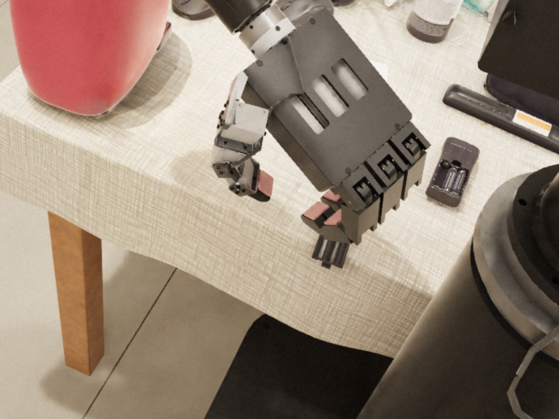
Along the camera's viewing axis, the long black bar located at column 501, row 108 is 39.8 in out.
Compared with point column 501, row 132, point column 73, row 272 is farther from the lens by 6.6 in.
The depth at point column 522, row 305 is 19.3 in.
A straight line from the long black bar located at column 501, row 108 to point column 501, row 132 would be 1.3 in long.
